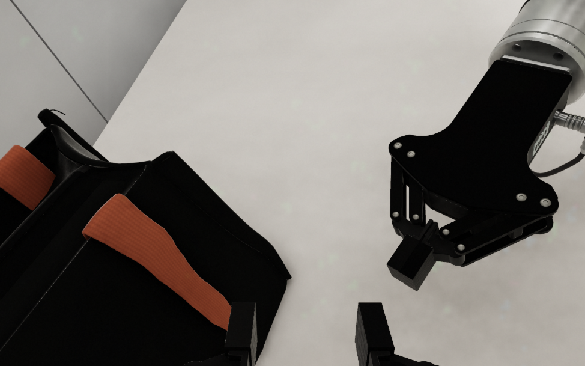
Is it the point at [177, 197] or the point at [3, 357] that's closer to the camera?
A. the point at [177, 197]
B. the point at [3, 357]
B. the point at [3, 357]
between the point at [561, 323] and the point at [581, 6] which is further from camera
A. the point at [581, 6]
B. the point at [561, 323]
B. the point at [561, 323]
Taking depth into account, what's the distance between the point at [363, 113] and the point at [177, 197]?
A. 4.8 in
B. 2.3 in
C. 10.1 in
C. 10.1 in
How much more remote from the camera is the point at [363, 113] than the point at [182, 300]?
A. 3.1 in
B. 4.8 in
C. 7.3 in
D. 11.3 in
C. 7.3 in
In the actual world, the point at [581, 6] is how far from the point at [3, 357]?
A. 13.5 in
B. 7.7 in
A. 13.5 in
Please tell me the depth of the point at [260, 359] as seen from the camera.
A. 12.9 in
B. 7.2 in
A. 12.9 in
